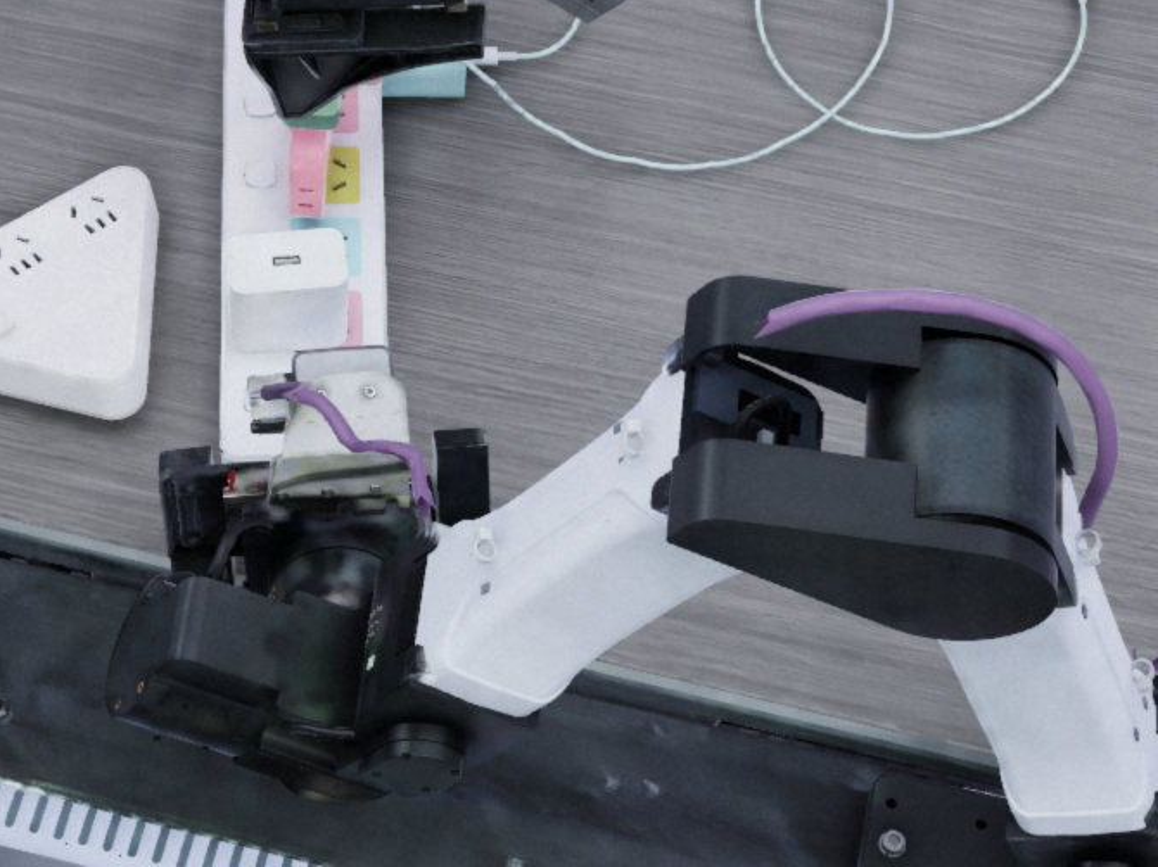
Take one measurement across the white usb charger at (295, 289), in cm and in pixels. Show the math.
Actual span ≈ 5.4 cm
Edges: (228, 295), (347, 286)
Span in pixels = √((347 - 228)² + (295 - 286)²) = 119 px
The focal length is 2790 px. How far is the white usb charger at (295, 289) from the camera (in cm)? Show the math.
Distance = focal length · actual span / span in pixels = 2790 · 5.4 / 119 = 126.6 cm
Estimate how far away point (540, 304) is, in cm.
136.8
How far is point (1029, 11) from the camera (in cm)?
148.0
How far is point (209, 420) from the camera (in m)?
1.324
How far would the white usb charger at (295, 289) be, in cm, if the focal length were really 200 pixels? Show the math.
Distance = focal length · actual span / span in pixels = 200 · 5.4 / 119 = 9.1 cm
